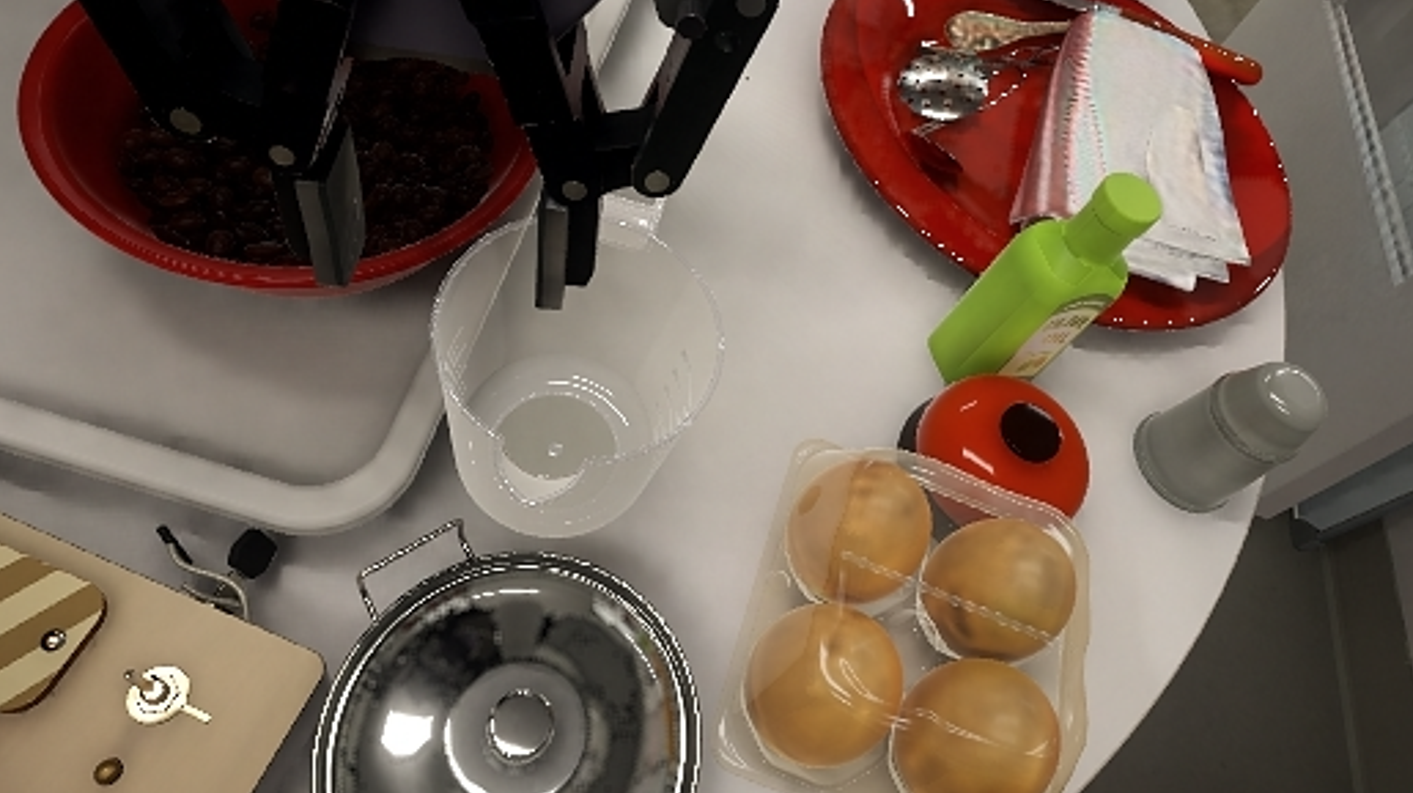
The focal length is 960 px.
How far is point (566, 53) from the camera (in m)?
0.203
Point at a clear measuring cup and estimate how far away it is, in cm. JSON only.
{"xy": [544, 451], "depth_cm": 33.9}
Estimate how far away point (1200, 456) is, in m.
0.377
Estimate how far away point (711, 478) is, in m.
0.351
